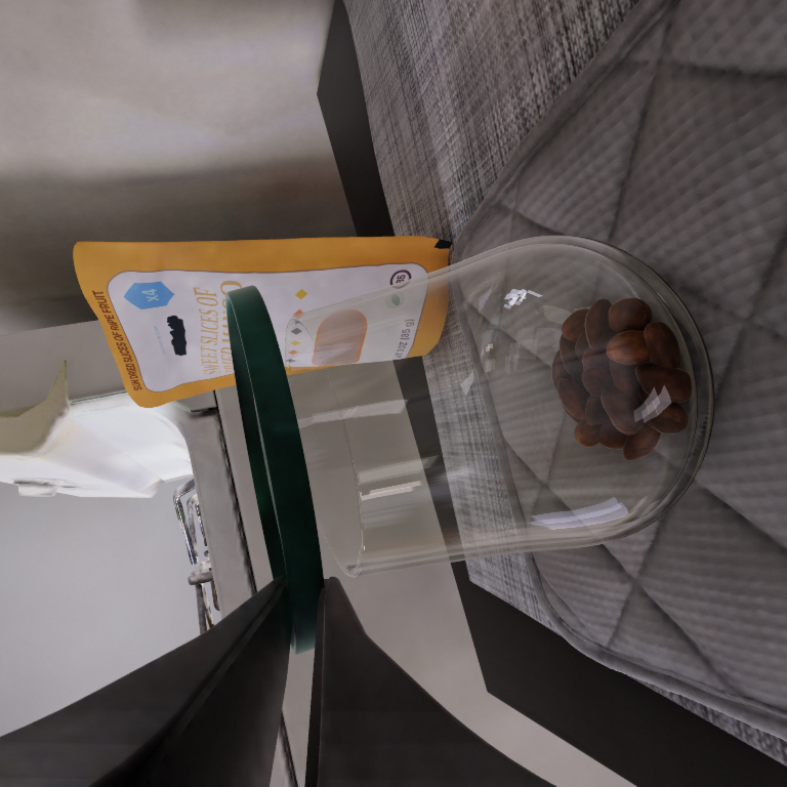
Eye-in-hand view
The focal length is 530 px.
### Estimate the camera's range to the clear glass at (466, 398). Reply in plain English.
The camera's distance to the clear glass at (466, 398) comes out to 11.4 cm.

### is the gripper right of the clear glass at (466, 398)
no

